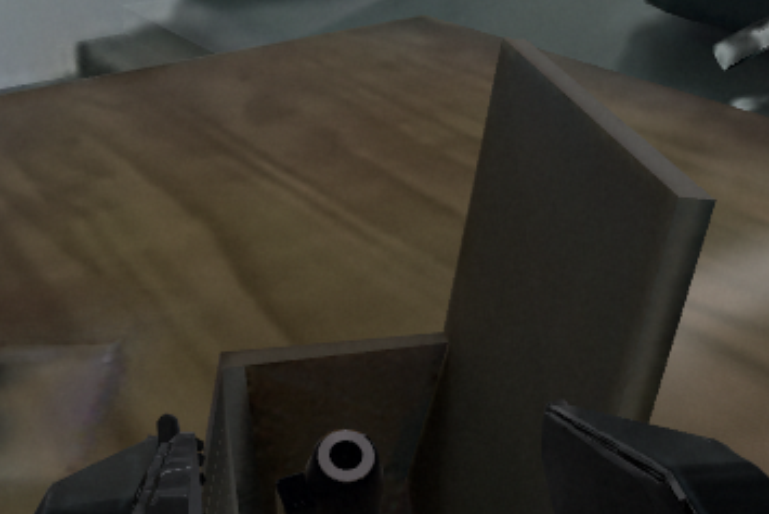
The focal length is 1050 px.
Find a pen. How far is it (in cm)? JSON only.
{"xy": [330, 512], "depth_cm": 13.4}
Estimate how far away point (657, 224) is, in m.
0.13
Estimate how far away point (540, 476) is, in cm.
16.5
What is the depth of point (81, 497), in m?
0.08
